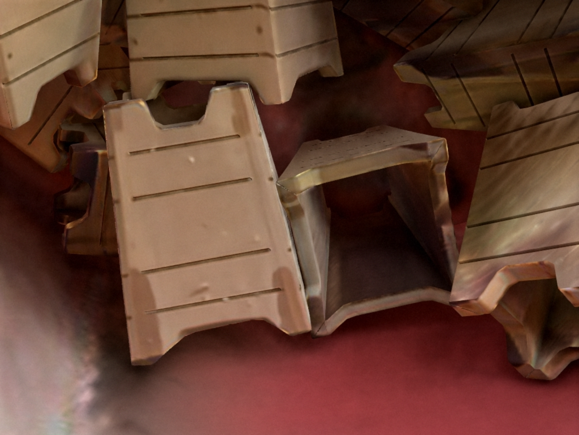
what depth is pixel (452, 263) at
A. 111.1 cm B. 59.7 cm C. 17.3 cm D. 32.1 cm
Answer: D
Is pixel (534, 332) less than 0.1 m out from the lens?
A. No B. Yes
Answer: A
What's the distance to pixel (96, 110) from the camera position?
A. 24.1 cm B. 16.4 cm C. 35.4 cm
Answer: C
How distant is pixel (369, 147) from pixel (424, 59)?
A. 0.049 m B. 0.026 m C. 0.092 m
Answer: A
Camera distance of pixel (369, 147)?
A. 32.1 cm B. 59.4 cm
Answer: A
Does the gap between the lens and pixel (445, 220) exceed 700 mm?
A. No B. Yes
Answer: A
